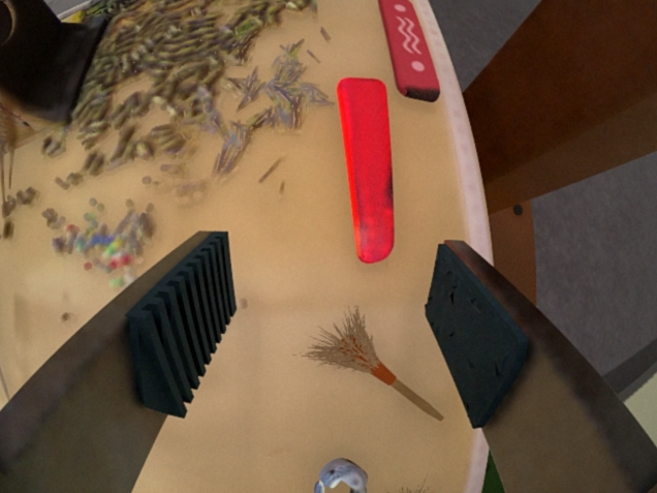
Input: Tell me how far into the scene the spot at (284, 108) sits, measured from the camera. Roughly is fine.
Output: approx. 12 cm
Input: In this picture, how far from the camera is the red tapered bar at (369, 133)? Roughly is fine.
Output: approx. 11 cm
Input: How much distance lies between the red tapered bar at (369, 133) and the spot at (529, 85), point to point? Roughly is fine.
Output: approx. 22 cm
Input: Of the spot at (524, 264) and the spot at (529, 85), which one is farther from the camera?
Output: the spot at (524, 264)
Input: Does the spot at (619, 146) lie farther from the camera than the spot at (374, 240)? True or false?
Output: true
